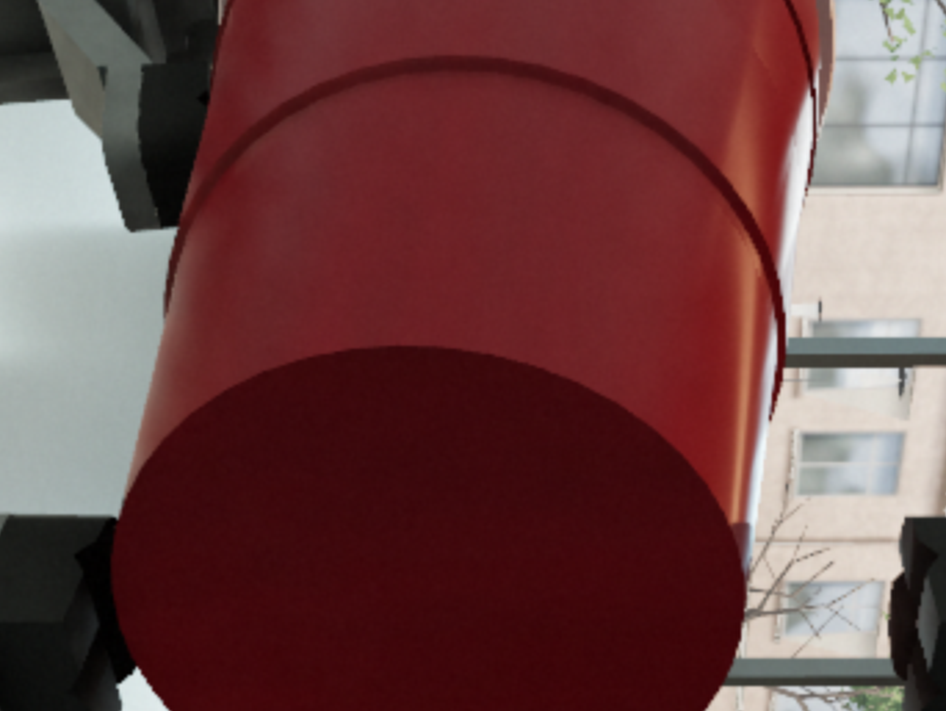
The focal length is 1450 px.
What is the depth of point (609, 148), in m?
0.14
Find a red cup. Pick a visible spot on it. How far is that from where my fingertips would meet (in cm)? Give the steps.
Where the fingertips would meet: pixel (514, 556), depth ~ 14.7 cm
Red cup: pixel (327, 532), depth ~ 12.5 cm
Ahead = object depth - fingertip depth = 12.5 - 14.7 = -2.2 cm
Right of the fingertips ~ -1.5 cm
Down from the fingertips ~ -0.3 cm
Straight-line distance = sqrt(ahead**2 + right**2 + down**2) = sqrt((-2.2)**2 + (-1.5)**2 + (-0.3)**2) = 2.7 cm
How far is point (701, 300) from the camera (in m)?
0.13
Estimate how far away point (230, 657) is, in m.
0.13
